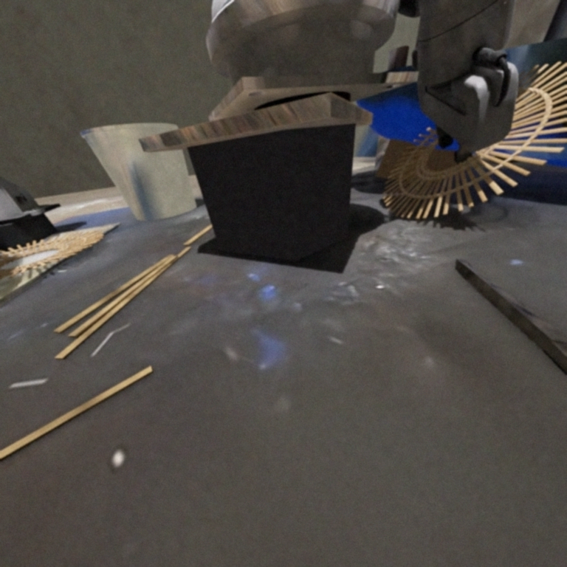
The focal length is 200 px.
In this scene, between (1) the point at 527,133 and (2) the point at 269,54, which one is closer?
(2) the point at 269,54

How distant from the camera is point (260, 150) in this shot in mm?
227

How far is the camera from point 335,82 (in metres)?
0.219

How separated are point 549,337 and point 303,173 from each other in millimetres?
254

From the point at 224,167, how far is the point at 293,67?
0.127 metres

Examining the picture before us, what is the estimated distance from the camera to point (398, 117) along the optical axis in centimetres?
57.2

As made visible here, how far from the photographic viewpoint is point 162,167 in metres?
0.551

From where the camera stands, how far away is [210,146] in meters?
0.251

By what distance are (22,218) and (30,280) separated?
286mm

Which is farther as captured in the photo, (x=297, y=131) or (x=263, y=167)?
(x=263, y=167)

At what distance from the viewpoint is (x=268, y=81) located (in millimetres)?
197

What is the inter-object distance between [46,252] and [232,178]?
0.496 metres

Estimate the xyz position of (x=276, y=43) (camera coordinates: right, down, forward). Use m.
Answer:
(-0.007, -0.244, 0.202)

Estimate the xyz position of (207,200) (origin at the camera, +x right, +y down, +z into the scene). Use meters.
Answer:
(-0.115, -0.126, 0.302)

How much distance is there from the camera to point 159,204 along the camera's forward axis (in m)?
0.587

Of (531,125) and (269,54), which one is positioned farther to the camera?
(531,125)

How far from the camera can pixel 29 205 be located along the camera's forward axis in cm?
53.5
